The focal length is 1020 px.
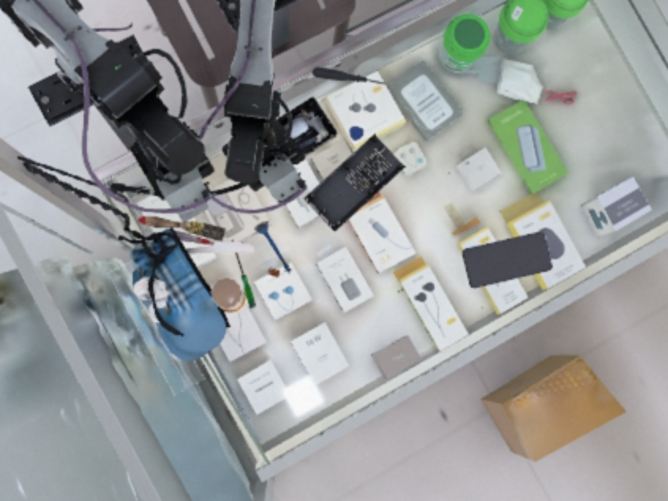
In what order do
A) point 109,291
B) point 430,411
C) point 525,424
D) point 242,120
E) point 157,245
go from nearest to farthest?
point 242,120
point 157,245
point 109,291
point 525,424
point 430,411

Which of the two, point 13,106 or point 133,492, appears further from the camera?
point 13,106

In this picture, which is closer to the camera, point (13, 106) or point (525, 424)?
point (525, 424)

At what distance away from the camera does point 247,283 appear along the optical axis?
184.6cm

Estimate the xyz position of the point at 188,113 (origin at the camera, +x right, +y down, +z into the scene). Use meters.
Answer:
(-0.372, -0.352, 2.630)

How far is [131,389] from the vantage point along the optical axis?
1863mm

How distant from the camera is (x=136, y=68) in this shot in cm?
130.3

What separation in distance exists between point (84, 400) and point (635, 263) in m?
1.053

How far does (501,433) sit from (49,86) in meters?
1.401

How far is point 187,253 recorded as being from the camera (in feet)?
5.968

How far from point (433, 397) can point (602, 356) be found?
45.8 cm

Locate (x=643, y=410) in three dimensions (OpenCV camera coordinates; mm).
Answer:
(806, 416, 2609)

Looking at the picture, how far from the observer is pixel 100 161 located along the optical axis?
2.606 meters

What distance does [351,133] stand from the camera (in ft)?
6.214

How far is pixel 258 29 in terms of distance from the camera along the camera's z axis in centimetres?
151.0

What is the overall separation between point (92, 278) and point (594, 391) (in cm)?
117.1

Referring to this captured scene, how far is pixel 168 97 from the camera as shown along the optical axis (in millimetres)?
2631
